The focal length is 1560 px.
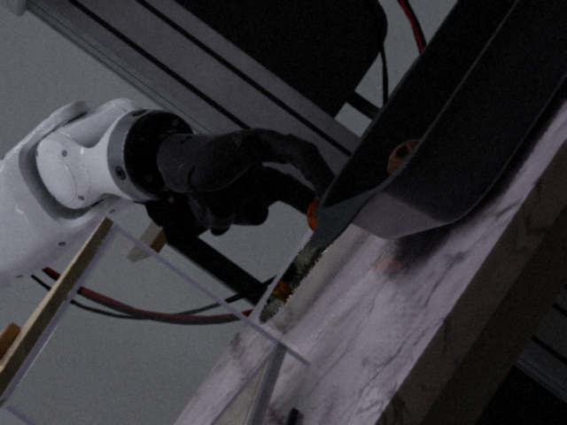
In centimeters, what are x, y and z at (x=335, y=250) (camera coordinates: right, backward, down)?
(4.2, -127.0, 3.1)

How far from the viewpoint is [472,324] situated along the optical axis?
2.882 ft

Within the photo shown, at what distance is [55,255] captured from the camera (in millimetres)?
1463

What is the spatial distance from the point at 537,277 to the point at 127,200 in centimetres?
57.3

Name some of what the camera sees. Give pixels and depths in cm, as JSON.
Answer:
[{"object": "black baking tray", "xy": [488, 99], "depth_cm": 96.7}]

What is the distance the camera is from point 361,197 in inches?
39.78

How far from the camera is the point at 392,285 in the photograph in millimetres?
1056

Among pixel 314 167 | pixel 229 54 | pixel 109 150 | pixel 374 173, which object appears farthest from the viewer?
pixel 229 54

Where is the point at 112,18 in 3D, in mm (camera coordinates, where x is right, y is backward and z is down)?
(-183, -1668, -208)

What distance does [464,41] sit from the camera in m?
1.21

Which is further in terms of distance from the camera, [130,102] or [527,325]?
[130,102]

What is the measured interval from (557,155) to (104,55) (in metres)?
0.88

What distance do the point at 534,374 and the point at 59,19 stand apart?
0.67 metres

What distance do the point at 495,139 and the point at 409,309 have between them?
0.12 meters

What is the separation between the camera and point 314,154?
1.28m

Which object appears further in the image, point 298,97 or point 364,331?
point 298,97

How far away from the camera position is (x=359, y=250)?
4.109ft

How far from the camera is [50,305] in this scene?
3.189 ft
